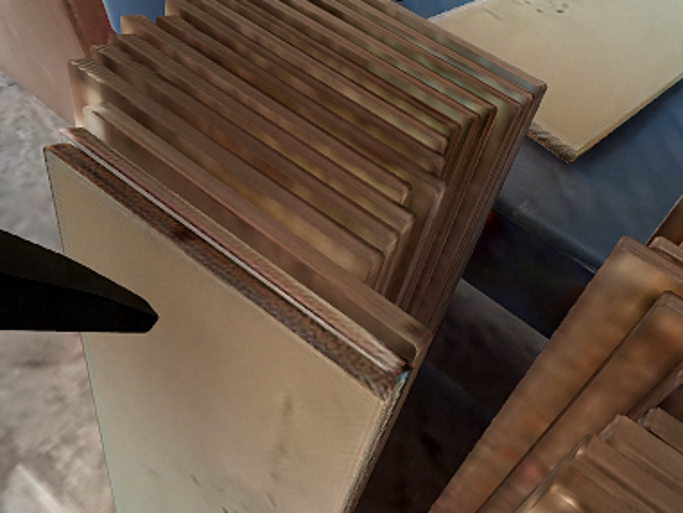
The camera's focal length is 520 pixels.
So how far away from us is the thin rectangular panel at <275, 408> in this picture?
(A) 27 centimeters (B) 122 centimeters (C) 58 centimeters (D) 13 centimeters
(D) 13 centimeters
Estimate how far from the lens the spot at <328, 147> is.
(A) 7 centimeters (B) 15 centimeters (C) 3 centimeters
(B) 15 centimeters
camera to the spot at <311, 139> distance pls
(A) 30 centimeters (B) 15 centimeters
(B) 15 centimeters
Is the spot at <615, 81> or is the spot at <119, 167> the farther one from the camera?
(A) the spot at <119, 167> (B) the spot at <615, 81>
(B) the spot at <615, 81>
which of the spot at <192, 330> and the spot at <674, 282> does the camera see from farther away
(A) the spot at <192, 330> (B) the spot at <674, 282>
(A) the spot at <192, 330>
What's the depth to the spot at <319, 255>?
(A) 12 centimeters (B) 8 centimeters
(A) 12 centimeters
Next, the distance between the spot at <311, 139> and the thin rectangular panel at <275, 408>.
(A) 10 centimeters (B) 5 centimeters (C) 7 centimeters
(C) 7 centimeters
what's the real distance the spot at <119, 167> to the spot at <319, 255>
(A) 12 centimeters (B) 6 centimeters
(B) 6 centimeters
